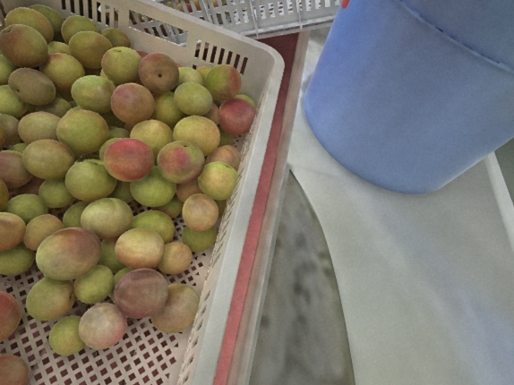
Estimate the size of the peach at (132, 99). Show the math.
Actual size ≈ 5.3 cm
Opposite edges: (132, 83), (132, 123)
Apparent size = 123 − 83 = 40 px
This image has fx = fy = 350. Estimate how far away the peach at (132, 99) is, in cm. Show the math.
Distance from the camera = focal length × actual size ÷ apparent size = 350 × 5.3 ÷ 40 = 46.4 cm
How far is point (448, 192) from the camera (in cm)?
50.9
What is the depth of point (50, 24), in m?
0.514
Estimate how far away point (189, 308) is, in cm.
41.2
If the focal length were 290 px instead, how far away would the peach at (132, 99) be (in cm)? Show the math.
Distance from the camera = focal length × actual size ÷ apparent size = 290 × 5.3 ÷ 40 = 38.4 cm
